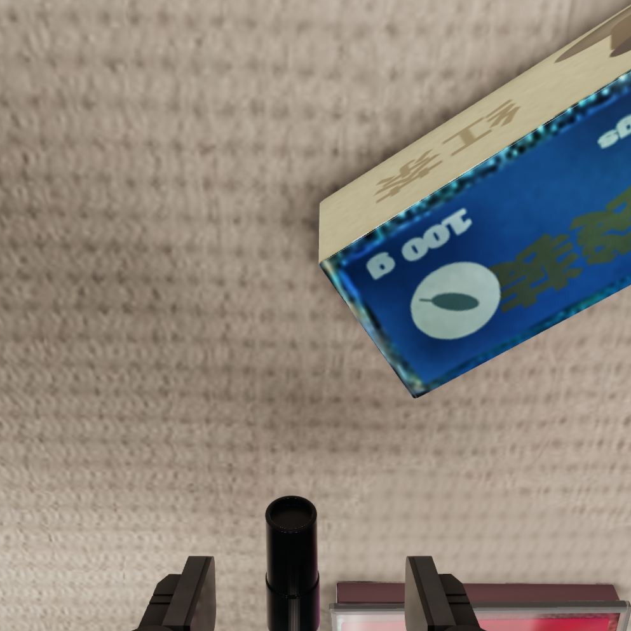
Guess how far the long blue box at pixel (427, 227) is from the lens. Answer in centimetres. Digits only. 17.8
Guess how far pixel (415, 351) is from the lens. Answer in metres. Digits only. 0.195
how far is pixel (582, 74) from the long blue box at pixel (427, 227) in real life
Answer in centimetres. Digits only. 5.2
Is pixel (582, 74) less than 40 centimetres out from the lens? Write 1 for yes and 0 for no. 1
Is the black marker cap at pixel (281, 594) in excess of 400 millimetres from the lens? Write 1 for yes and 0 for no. 0
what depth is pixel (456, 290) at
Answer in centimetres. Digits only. 18.6
